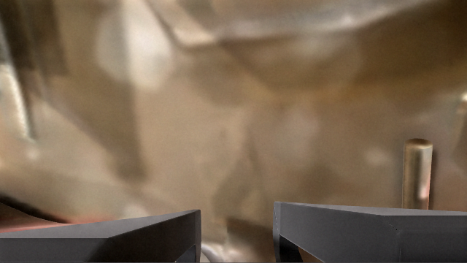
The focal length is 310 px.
Looking down from my wrist, is the spot at 67,221 off to my left? Yes or no?
=> yes
What's the spacing between the jaw tips and the spot at 233,166, in cm? Number only.
=> 2.1
Which side of the fingers is the spot at 224,213 on, and how far over, in cm? Number only. Count right as positive.
=> -0.5
Question for the scene: gripper goes 2.8 centimeters ahead in its facing direction — is the spot at 224,213 still beyond it? Yes or no?
=> no
Would moving the gripper 3 centimeters in its pointing direction leave it still before the spot at 67,221? Yes or no?
=> no
